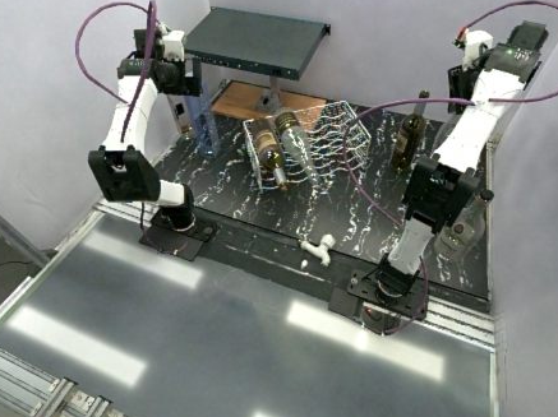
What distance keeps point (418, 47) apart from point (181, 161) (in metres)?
0.916

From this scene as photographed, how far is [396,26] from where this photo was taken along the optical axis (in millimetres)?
1079

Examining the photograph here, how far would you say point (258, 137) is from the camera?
3.315ft

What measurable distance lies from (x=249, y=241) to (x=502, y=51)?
74.1 cm

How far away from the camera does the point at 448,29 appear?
1.030 metres

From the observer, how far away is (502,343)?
764 mm

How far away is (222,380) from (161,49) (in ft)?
2.518

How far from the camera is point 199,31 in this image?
1.153m

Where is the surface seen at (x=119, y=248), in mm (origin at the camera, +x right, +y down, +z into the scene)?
(-460, 109, 992)

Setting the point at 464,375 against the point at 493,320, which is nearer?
the point at 464,375

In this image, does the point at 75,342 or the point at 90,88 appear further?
the point at 90,88

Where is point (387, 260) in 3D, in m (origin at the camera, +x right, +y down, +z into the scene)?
(0.244, 0.114, 0.752)

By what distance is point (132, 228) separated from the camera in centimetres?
103.1

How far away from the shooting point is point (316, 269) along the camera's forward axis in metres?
0.932

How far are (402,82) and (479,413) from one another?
104.5 centimetres

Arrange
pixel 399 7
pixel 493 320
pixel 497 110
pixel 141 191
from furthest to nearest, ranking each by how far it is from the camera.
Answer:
1. pixel 399 7
2. pixel 493 320
3. pixel 141 191
4. pixel 497 110

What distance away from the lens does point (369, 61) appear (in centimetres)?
121.0
